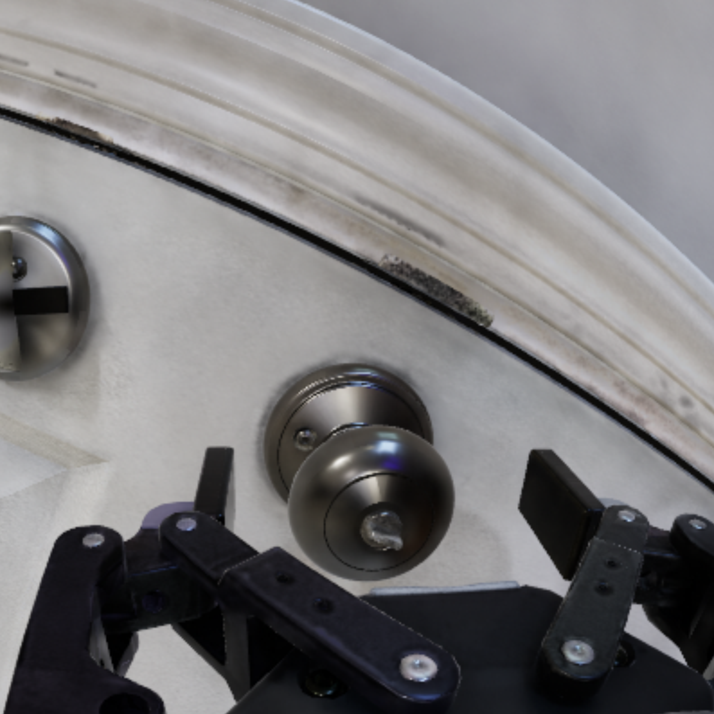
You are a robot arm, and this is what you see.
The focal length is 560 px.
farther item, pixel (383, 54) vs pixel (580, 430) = Pixel (580, 430).
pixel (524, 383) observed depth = 22.3 cm.
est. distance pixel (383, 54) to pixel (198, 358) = 12.4 cm.
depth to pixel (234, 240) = 19.1 cm.
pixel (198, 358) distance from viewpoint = 19.9 cm.
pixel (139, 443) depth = 20.2 cm.
